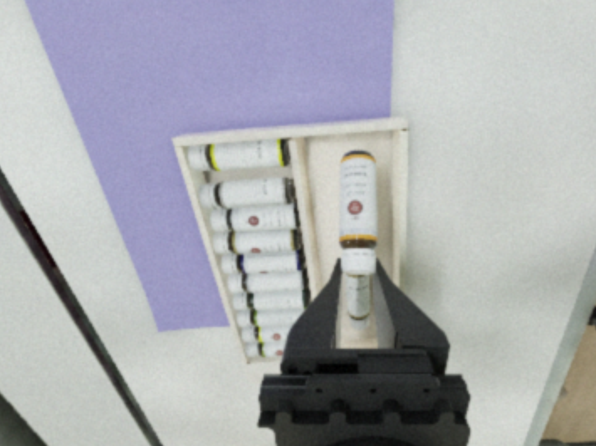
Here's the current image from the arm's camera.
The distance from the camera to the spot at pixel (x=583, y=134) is 23.5 cm.
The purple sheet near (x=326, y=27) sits 23.1 cm from the camera.
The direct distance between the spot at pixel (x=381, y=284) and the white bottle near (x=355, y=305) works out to 15.2 cm.
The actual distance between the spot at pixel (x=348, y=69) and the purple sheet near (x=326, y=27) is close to 3.2 cm.
